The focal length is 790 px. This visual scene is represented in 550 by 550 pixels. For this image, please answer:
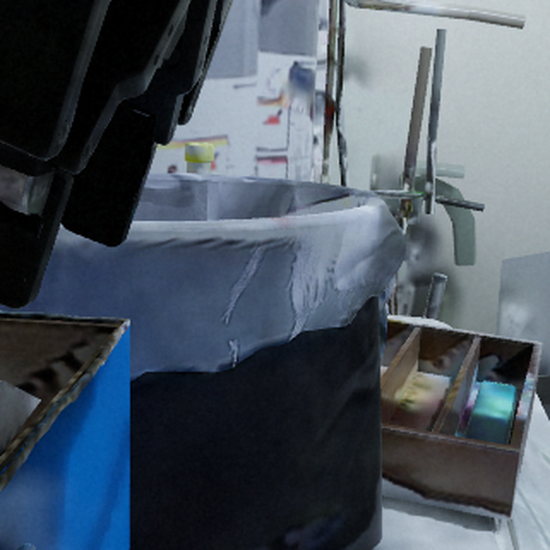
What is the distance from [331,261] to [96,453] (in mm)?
203

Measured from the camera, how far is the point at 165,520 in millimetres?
480

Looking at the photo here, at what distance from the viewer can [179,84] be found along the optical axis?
25.7cm

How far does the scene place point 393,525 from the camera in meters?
0.602

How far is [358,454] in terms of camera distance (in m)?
0.521

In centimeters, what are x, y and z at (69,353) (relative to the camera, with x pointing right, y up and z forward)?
(-7.6, -3.0, 31.0)

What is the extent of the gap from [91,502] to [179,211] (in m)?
0.336

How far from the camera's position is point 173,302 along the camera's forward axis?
41.7 cm

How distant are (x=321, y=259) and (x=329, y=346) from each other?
62 mm

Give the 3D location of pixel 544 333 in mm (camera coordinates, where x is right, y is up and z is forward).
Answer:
(674, -146, 1920)

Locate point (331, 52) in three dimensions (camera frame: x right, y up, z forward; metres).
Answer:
(0.153, 0.589, 2.120)

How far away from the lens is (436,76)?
185.7cm

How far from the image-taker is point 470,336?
33.90 inches

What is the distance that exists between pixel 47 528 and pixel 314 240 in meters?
0.236

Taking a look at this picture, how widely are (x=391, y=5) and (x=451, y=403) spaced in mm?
1101

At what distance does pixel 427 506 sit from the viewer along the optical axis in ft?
2.068

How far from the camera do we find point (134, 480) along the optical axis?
0.464 m
